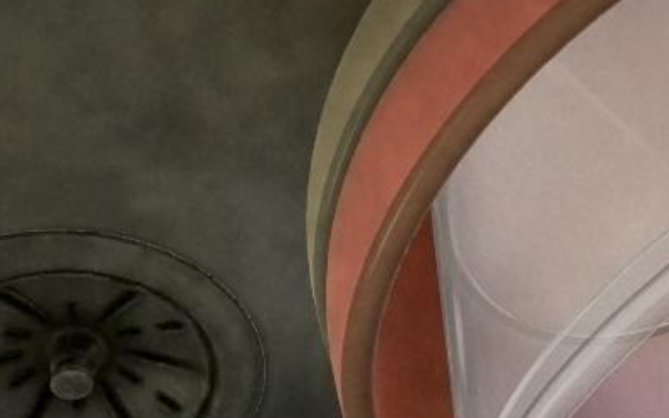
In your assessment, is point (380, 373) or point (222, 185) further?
point (222, 185)

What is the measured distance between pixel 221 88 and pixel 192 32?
0.60 inches

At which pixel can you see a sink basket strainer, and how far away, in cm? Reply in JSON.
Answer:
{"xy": [39, 407], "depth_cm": 27.6}

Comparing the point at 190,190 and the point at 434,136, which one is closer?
the point at 434,136

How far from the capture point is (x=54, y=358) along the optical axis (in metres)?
0.26

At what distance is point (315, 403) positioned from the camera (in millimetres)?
275

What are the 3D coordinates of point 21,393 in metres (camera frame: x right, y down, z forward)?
(-0.099, 0.059, 0.272)

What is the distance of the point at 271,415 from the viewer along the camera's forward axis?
0.28 m

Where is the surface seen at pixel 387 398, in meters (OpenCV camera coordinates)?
(0.010, 0.037, 0.161)

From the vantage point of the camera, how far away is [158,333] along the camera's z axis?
0.27 meters

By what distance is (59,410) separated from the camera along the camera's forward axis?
27.8cm

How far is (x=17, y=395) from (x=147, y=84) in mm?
125

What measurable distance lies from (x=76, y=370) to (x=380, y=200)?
0.17 m

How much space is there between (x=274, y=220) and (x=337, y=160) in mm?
101

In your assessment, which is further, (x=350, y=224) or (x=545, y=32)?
(x=350, y=224)

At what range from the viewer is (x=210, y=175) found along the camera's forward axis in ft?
0.72

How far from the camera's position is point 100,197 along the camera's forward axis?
0.22 metres

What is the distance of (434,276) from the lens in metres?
0.19
